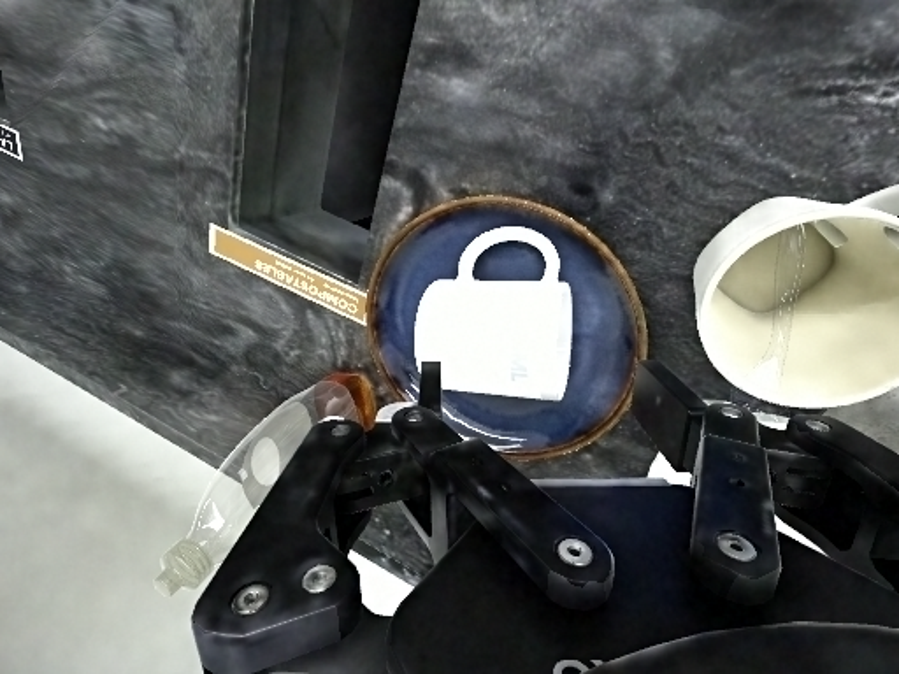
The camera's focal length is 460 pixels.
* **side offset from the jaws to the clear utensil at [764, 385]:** right 0.12 metres
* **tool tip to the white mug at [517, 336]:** 0.11 metres
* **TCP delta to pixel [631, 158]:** right 0.09 metres, up 0.08 metres and forward 0.17 metres
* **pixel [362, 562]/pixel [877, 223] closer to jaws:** pixel [877, 223]
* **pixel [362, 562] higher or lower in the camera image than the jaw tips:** lower
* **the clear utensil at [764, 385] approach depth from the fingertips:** 0.04 metres
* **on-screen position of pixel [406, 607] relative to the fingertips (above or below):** below
